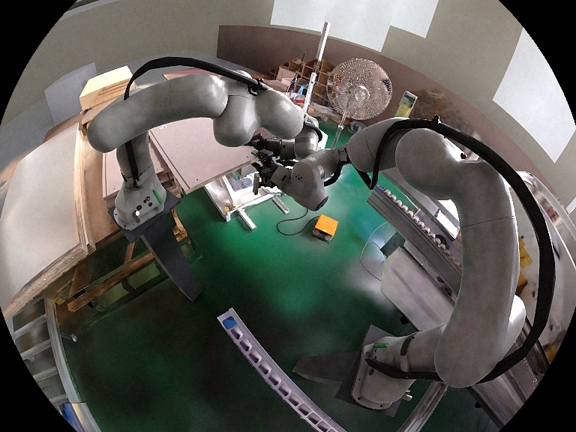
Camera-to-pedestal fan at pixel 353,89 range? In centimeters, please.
180.4cm.
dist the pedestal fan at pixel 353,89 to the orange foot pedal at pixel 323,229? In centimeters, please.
147.4cm.
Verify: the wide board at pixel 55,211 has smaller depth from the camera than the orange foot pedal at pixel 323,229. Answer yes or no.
Yes.
